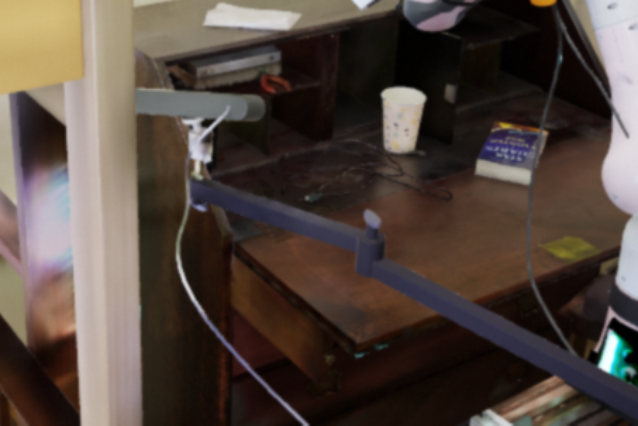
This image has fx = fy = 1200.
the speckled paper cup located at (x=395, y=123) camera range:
8 feet
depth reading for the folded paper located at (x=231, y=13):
8 feet
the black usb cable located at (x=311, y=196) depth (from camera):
7 feet
